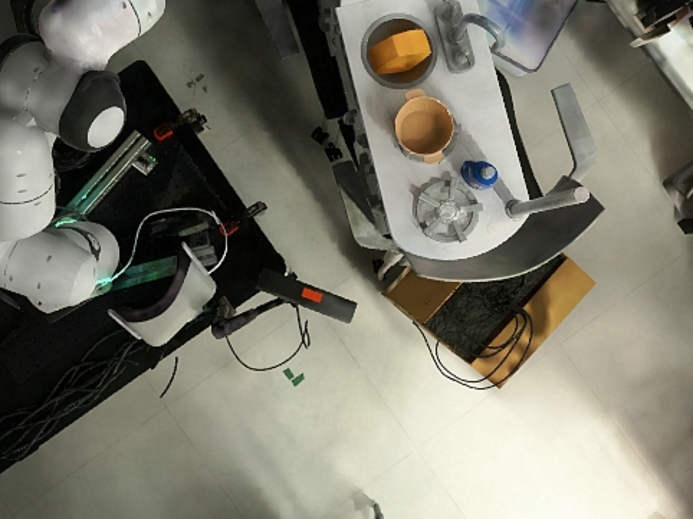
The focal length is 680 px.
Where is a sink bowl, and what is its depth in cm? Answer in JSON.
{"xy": [401, 82], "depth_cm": 148.7}
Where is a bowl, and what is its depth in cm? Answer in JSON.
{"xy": [419, 135], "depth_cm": 140.5}
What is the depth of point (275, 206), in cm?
231.3
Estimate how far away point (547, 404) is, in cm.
232.3
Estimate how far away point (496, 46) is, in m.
1.343
